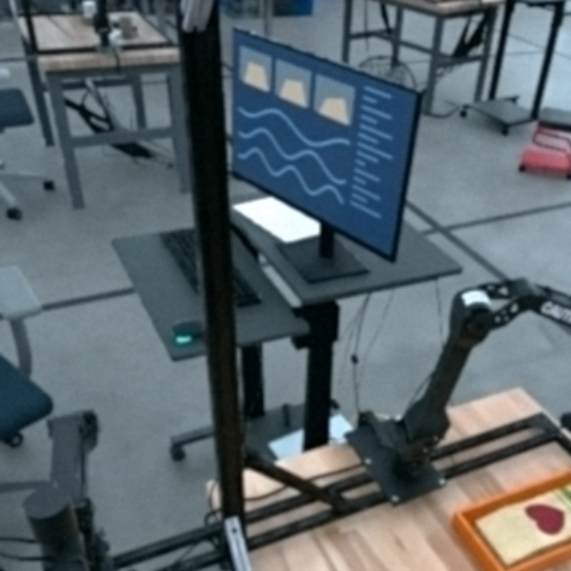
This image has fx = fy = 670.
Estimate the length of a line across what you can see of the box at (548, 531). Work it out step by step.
Real size ~ 16.1 cm
Edge pixels: (528, 484), (561, 562)
Size in pixels = sqrt((561 - 528)**2 + (562 - 484)**2) = 85 px
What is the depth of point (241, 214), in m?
1.914
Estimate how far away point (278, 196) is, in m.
1.690
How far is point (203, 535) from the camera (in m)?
1.193
